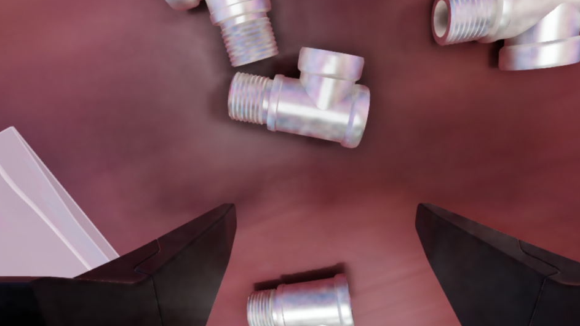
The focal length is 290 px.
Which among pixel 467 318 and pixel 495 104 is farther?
pixel 495 104

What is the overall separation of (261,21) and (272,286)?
0.449ft

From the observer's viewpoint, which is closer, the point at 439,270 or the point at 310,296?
the point at 439,270

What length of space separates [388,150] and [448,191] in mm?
39

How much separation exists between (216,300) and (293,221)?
0.226 feet

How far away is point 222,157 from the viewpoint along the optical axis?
0.14 meters

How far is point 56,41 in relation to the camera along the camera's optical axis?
12.2 centimetres

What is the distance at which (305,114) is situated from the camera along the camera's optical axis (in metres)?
0.11

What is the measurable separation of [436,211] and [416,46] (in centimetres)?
7.1

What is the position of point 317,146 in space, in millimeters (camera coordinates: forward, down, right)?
(136, -8, 13)

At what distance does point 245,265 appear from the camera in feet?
0.53

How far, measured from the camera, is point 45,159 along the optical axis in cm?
14.1

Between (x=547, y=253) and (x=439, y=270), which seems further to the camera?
(x=439, y=270)

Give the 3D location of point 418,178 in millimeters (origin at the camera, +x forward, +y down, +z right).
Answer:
(140, 7, 64)

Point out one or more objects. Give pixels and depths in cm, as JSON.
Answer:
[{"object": "silver pipe fitting", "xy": [322, 313], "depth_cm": 14.0}]

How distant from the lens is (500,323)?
2.64 inches

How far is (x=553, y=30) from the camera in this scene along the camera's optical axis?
0.314 feet

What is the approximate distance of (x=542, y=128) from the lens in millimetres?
130
